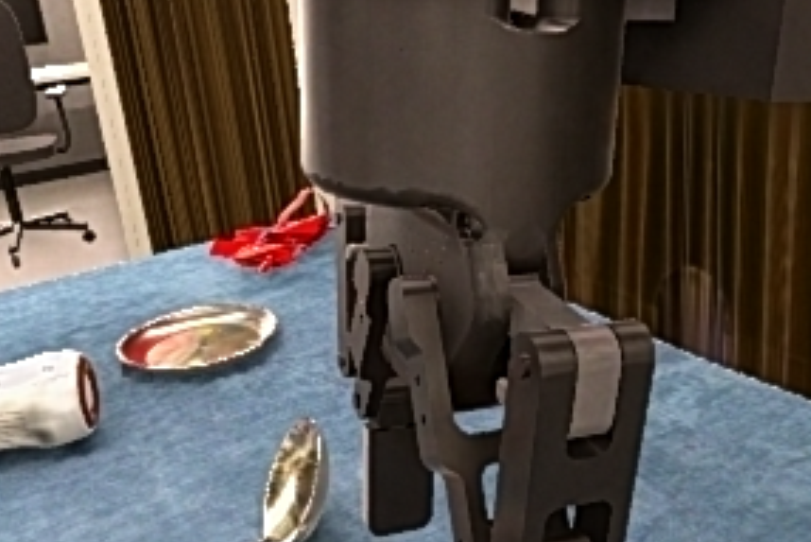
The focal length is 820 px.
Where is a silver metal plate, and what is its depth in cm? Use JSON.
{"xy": [188, 344], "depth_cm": 72.4}
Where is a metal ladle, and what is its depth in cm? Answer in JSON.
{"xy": [284, 509], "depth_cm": 46.6}
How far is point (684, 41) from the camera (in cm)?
19.8
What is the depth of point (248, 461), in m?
0.535
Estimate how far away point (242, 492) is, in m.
0.502
